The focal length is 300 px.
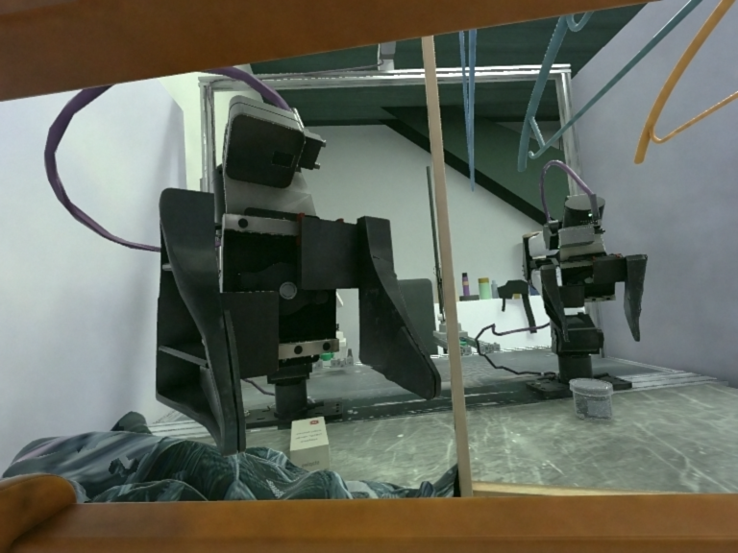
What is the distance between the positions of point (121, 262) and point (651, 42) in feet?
2.604

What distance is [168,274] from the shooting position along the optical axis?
0.474 feet

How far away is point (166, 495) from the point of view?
24.9cm

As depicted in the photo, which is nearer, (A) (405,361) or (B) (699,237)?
(A) (405,361)

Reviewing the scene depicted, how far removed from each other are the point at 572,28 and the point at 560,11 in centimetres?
36.1

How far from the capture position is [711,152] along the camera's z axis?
617 millimetres

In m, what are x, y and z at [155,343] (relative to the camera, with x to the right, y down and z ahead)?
(-0.476, 0.149, 0.667)

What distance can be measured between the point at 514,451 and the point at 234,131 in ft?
1.626

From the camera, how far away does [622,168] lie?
0.817m

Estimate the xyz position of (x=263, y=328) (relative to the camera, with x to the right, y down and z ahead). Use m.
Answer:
(-0.062, 0.031, 0.175)

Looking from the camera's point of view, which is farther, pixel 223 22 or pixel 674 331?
pixel 674 331

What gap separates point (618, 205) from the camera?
83.9 cm

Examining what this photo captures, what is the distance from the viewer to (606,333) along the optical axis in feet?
3.011

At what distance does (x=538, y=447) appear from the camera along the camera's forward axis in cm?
42.3

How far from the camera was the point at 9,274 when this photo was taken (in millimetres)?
384

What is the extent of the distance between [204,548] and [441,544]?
2.78 inches

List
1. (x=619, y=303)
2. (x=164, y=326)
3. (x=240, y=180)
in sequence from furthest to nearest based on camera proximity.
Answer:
(x=619, y=303)
(x=240, y=180)
(x=164, y=326)
